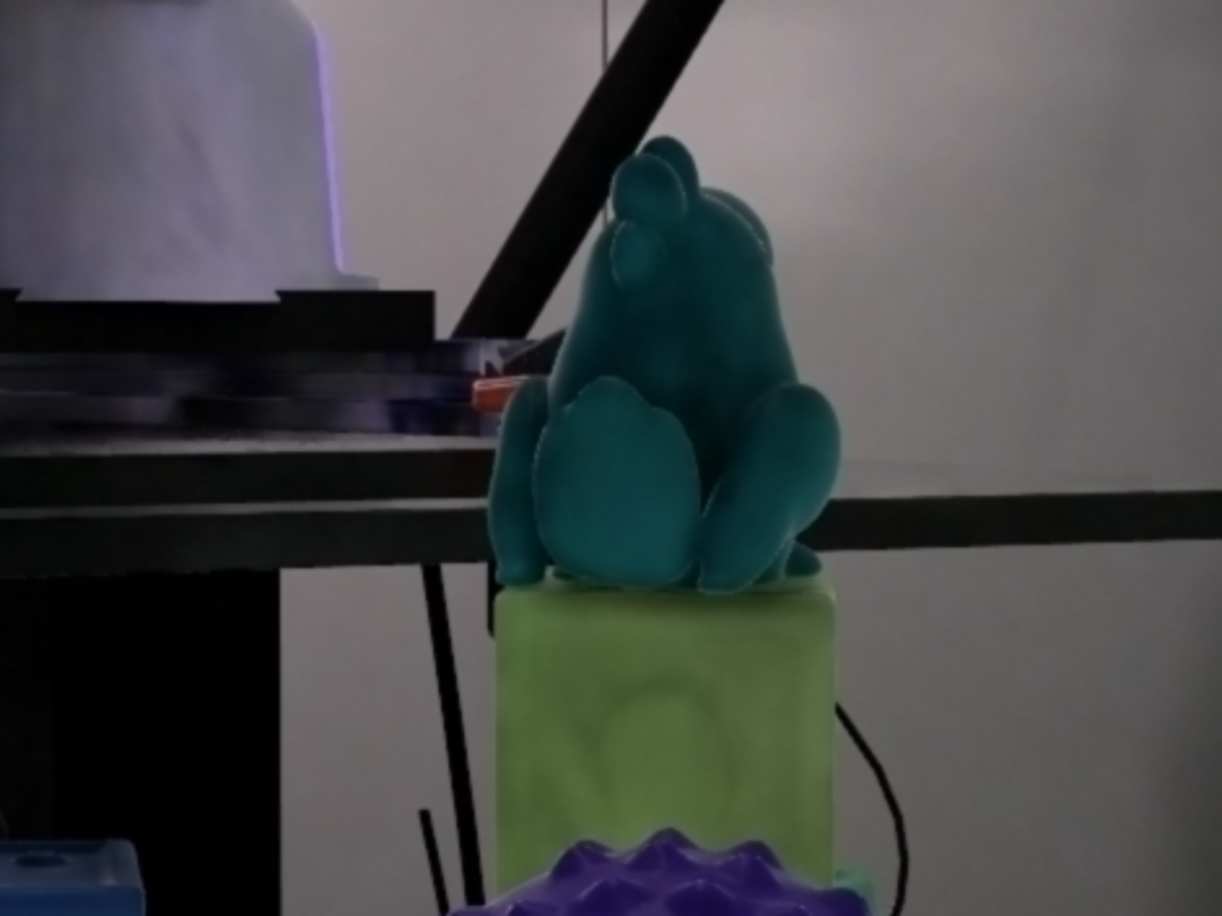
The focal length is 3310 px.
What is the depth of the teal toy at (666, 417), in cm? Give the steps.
True size ≈ 7.3 cm
Endpoints: (660, 588), (677, 140)
Size in the image = √((677 - 660)² + (588 - 140)²) = 448 px
Distance = focal length · true size / size in the image = 3310 · 7.3 / 448 = 53.9 cm
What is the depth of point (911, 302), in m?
1.723
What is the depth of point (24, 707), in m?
0.844
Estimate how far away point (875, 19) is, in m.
1.751
